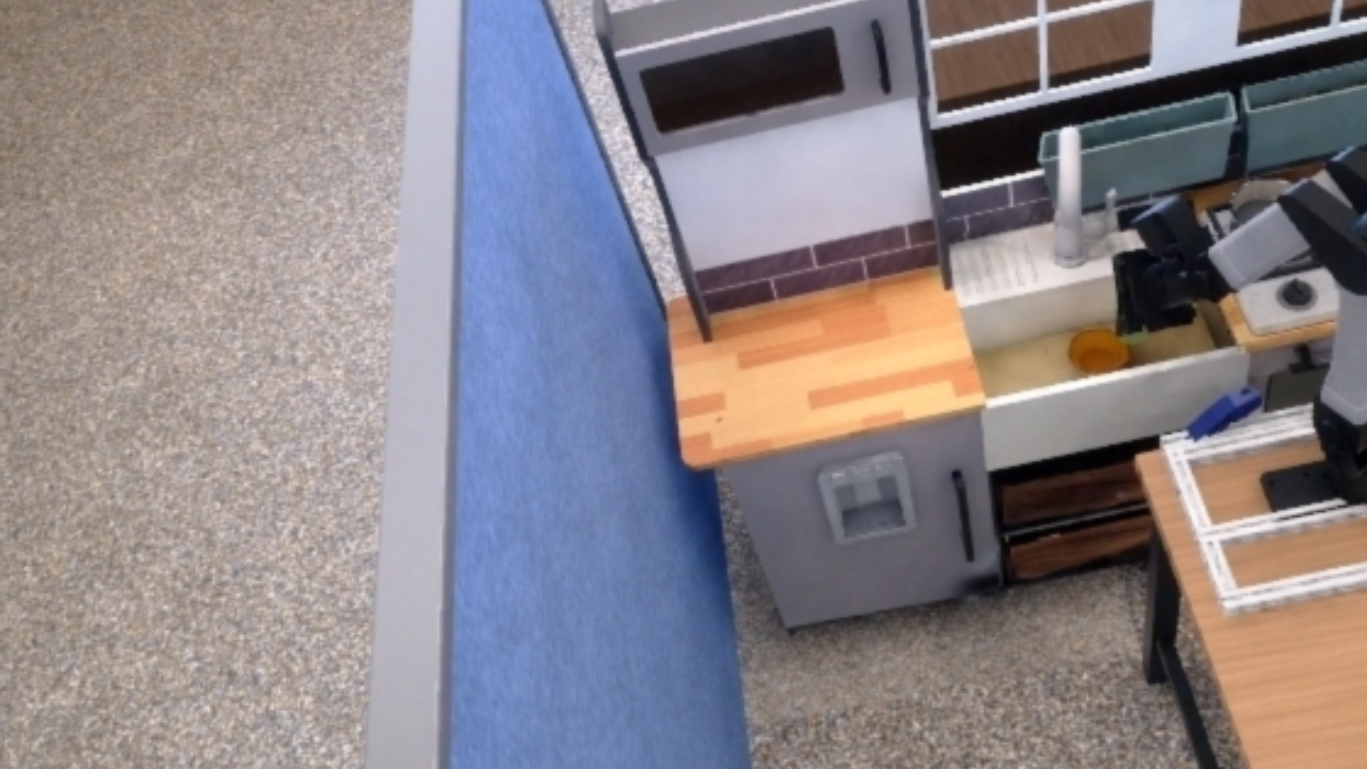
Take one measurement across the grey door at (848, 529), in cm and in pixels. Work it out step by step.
Real size ≈ 33.5 cm
Edges: (757, 549), (990, 499)
Apparent size = √((990 - 757)² + (549 - 499)²) = 238 px
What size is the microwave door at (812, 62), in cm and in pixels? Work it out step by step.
Real size ≈ 32.1 cm
Edges: (631, 104), (912, 40)
Apparent size = √((912 - 631)² + (104 - 40)²) = 288 px
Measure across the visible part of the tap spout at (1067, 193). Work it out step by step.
Real size ≈ 15.6 cm
Edges: (1067, 127), (1067, 258)
Apparent size = 258 - 127 = 131 px
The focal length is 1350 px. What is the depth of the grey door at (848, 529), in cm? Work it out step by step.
Depth = focal length × real size / apparent size = 1350 × 33.5 / 238 = 190.0 cm
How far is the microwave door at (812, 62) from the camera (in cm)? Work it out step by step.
Depth = focal length × real size / apparent size = 1350 × 32.1 / 288 = 150.5 cm
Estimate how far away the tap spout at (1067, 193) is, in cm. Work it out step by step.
Depth = focal length × real size / apparent size = 1350 × 15.6 / 131 = 160.8 cm
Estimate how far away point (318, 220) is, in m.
2.950
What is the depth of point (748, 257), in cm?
178.8
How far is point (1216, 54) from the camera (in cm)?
166.6
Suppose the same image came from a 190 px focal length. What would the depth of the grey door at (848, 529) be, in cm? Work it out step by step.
Depth = focal length × real size / apparent size = 190 × 33.5 / 238 = 26.7 cm
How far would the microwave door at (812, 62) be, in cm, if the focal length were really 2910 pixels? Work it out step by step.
Depth = focal length × real size / apparent size = 2910 × 32.1 / 288 = 324.3 cm
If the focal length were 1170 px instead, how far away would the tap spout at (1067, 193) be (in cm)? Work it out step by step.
Depth = focal length × real size / apparent size = 1170 × 15.6 / 131 = 139.3 cm
